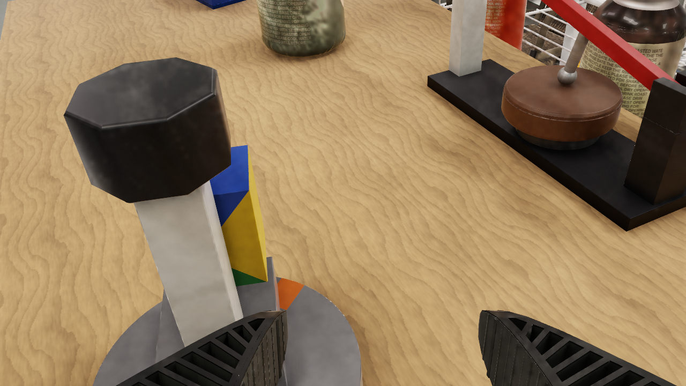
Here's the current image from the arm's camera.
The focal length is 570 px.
Is distance camera to the white wire rack @ (570,32) smaller than 300 millimetres? Yes or no?
=> no
Work out how far the spot at pixel (486,201) is from the camera's viewpoint. Measure in mm. Leave out the unit.
=> 292
Of the puck @ (552,105) and the spot at pixel (155,327), which is a longer way from the camera?
=> puck @ (552,105)
Is it the spot at pixel (590,286) or the spot at pixel (502,150) that's closer to the camera?
=> spot at pixel (590,286)
Which object, the spot at pixel (590,151) or the spot at pixel (202,309), has more distance to the camera?
=> spot at pixel (590,151)
